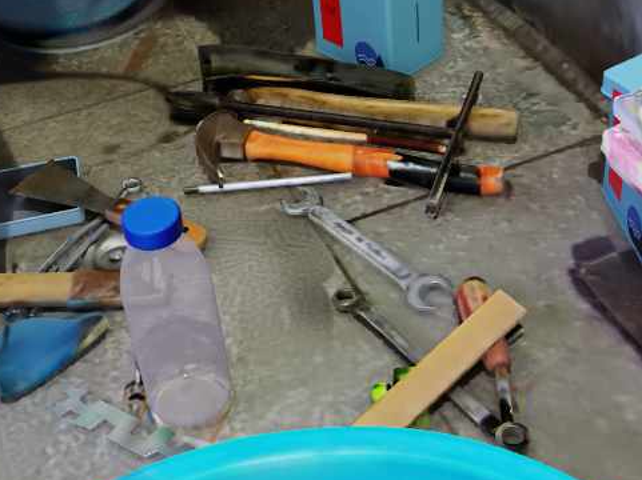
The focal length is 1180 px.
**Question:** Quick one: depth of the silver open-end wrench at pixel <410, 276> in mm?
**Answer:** Around 961mm.

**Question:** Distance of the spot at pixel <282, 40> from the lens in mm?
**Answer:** Around 1279mm.

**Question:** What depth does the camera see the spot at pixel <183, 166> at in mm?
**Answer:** Around 1118mm.

